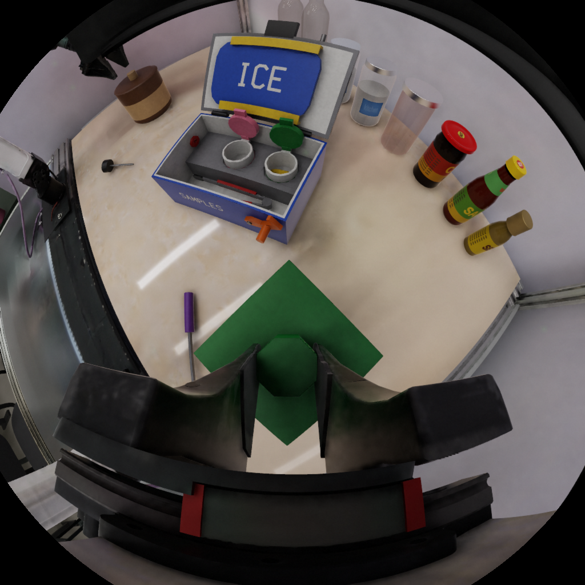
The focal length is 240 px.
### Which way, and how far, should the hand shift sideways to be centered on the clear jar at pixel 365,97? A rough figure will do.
right: 0.13 meters

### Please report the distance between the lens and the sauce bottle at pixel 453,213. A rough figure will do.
0.33 meters

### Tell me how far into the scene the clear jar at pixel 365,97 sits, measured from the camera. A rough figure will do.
0.31 meters

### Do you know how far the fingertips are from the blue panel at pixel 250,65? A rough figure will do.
0.36 meters

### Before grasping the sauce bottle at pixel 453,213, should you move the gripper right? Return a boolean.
true

